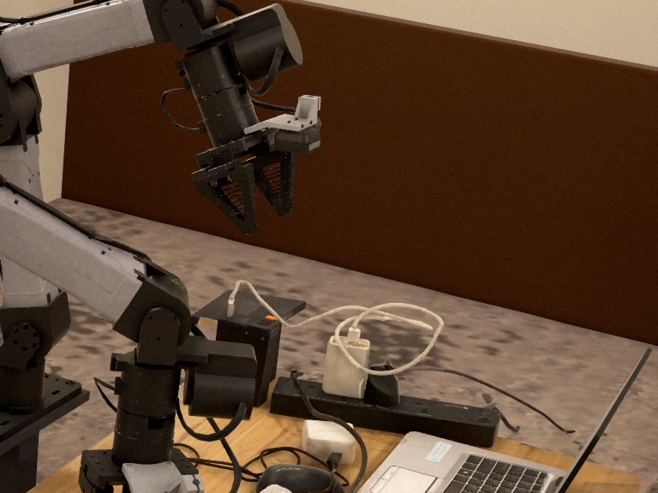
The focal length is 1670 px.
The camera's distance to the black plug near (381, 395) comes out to 2.11 m.
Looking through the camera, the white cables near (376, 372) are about 2.07 m away.
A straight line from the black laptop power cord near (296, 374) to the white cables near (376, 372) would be 0.14 m long.
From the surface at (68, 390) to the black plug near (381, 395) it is 0.39 m.
